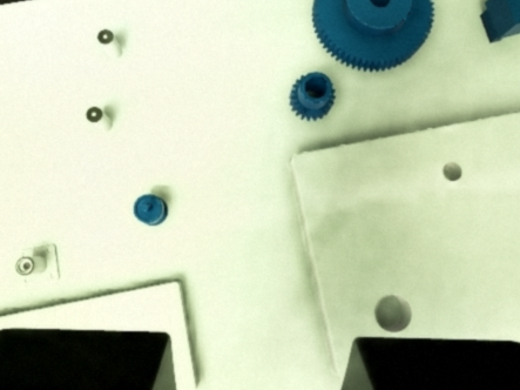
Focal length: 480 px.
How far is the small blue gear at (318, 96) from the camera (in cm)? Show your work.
Actual span: about 2.2 cm
Opposite edges: (289, 96), (334, 96)
Apparent span = 334 - 289 = 45 px
Depth = focal length * actual span / apparent span = 480 * 2.2 / 45 = 23.5 cm
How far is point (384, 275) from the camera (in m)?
0.221
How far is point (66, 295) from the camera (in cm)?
23.1
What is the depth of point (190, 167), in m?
0.242
